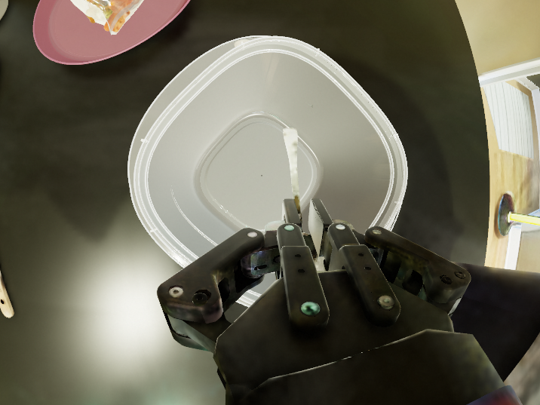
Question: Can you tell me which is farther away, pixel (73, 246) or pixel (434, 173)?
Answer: From the camera's viewpoint, the farther of pixel (73, 246) and pixel (434, 173) is pixel (434, 173).

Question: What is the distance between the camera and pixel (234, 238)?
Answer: Pixel (234, 238) appears at a camera distance of 116 mm.

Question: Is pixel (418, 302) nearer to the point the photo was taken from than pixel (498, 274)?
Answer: Yes.

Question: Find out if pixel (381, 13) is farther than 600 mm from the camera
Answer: No.

